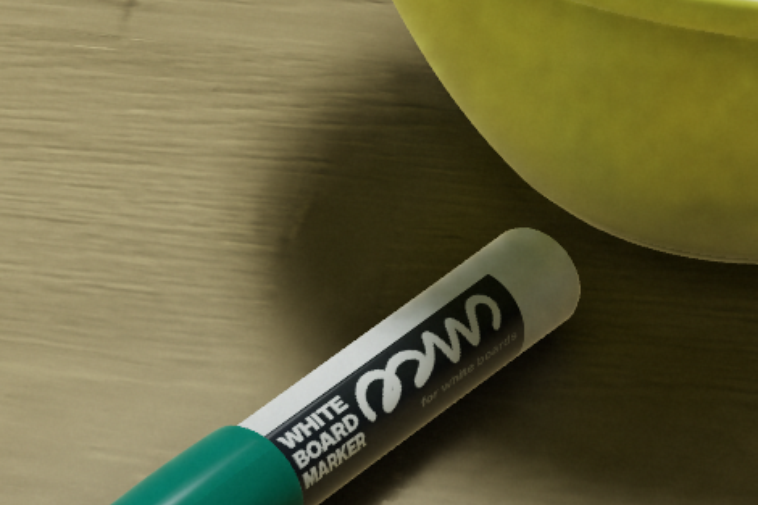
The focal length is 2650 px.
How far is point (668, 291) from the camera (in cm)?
46.1
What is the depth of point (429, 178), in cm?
48.7
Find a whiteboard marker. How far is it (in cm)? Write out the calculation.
Position in the image: (415, 362)
Edges: (386, 317), (451, 404)
Size in pixels = √((451 - 386)² + (404 - 317)²) = 109 px
True size ≈ 1.7 cm
Distance from the camera = focal length × true size / size in pixels = 2650 × 1.7 / 109 = 41.3 cm
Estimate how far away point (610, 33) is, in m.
0.405
